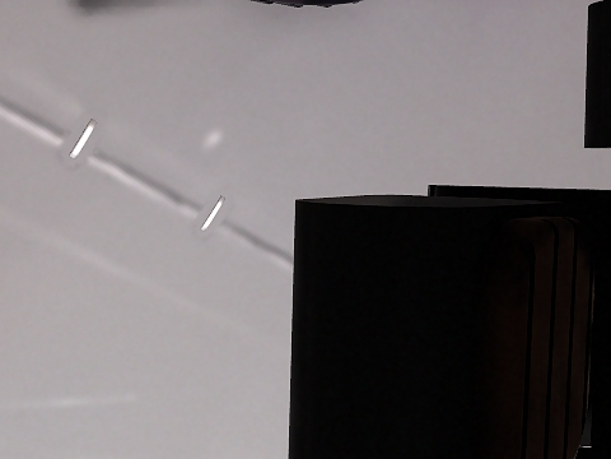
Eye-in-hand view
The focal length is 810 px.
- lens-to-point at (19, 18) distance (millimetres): 180
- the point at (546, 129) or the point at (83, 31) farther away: point at (546, 129)
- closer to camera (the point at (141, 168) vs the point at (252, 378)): point at (141, 168)
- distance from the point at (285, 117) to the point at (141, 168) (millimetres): 40
